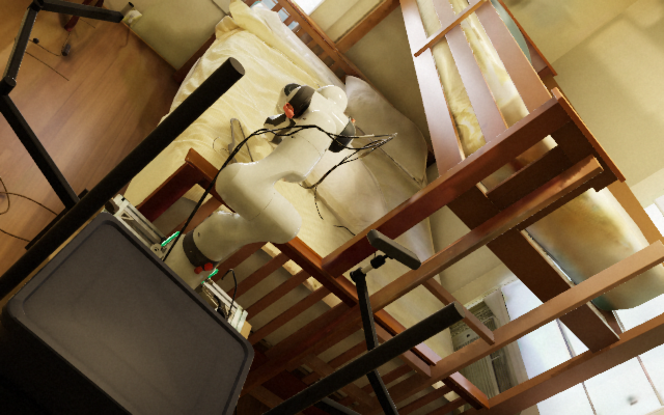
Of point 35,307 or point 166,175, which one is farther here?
point 166,175

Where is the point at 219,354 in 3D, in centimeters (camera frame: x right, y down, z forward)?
(-26.6, 34.6, 141.3)

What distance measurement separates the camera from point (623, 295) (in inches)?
87.37

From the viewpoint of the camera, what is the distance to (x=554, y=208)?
184.3 cm

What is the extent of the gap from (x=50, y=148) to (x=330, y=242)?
4.364 ft

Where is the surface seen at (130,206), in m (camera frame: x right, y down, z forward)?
(-0.563, -0.001, 1.669)

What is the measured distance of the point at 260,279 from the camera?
2046 millimetres

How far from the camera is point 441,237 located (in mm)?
3520

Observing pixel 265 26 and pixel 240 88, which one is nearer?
pixel 240 88

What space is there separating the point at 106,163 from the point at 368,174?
4.180ft

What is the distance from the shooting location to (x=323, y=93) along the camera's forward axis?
172.5cm

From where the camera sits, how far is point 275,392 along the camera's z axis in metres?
2.384

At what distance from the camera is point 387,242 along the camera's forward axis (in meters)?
1.493

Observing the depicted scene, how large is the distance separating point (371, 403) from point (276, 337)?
0.459 metres

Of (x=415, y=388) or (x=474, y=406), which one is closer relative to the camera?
(x=415, y=388)

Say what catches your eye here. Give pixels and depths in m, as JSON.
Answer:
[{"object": "dark rectangular container", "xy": [161, 367], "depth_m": 1.250}, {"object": "bunk bed", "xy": [536, 197], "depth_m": 1.764}, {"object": "white pillow", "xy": [371, 116], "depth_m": 3.512}]

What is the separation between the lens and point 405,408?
242.7 centimetres

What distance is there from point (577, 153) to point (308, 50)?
2.217 meters
